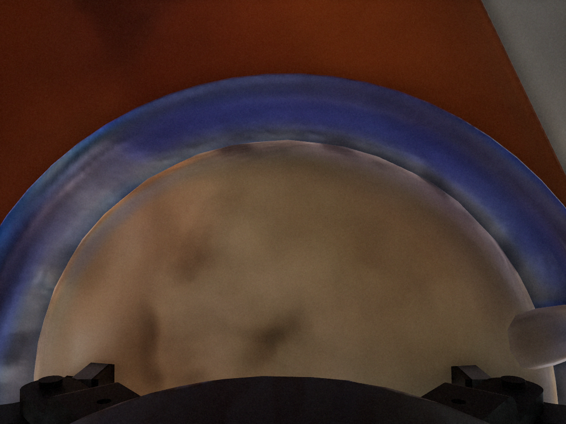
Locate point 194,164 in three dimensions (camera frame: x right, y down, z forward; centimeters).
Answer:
(-2.4, -1.3, 14.2)

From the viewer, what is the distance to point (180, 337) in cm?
13.1

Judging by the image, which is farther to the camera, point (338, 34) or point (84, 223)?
point (338, 34)

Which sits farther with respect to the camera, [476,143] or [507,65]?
[507,65]

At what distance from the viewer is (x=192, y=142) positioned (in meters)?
0.15

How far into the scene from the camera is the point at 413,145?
143 millimetres

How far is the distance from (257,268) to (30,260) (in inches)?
2.47

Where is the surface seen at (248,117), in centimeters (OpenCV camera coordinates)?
(-0.9, -2.6, 14.3)

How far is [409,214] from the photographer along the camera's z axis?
138mm

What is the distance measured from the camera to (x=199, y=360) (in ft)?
0.43

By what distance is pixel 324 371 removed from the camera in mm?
129

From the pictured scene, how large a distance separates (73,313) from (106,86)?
0.269 feet

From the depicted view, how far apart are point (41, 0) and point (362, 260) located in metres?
0.14

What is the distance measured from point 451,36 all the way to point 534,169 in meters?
0.05

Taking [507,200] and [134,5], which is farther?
[134,5]

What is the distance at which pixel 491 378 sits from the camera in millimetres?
119

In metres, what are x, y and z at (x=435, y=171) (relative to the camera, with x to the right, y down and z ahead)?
(0.043, -0.011, 0.147)

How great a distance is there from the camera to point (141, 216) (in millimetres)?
139

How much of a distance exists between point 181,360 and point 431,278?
0.07 meters

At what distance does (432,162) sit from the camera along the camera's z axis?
0.14 meters

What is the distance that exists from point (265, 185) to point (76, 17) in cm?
10.0
